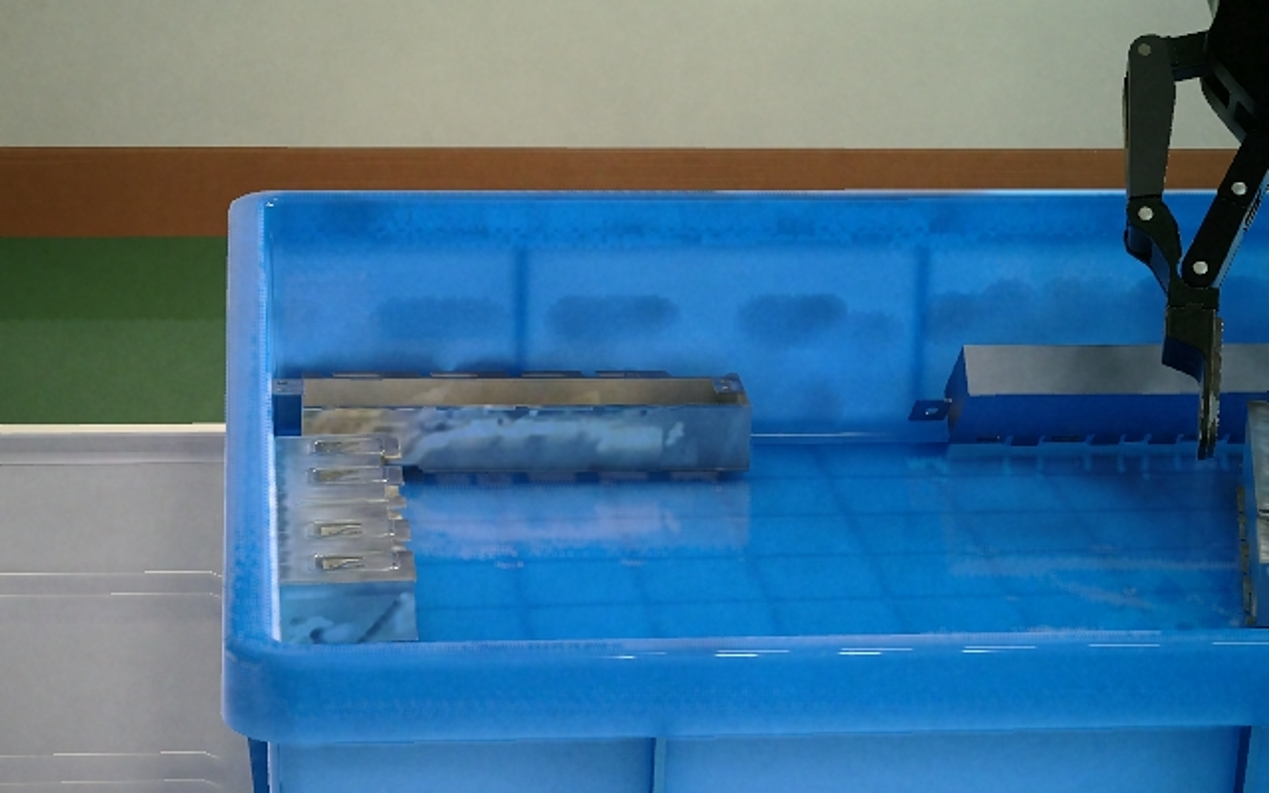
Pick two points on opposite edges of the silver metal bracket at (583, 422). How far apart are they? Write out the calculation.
Physical size ≈ 12.7 cm
Edges: (301, 422), (751, 422)
Size in pixels = 751 − 301 = 450 px
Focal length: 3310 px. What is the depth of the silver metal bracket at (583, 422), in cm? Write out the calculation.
Depth = focal length × physical size ÷ size in pixels = 3310 × 12.7 ÷ 450 = 93.4 cm
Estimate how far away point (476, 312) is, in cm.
95.8
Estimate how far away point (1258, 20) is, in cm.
92.0
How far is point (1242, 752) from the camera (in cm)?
65.8
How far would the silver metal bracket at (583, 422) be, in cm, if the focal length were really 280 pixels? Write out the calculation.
Depth = focal length × physical size ÷ size in pixels = 280 × 12.7 ÷ 450 = 7.9 cm
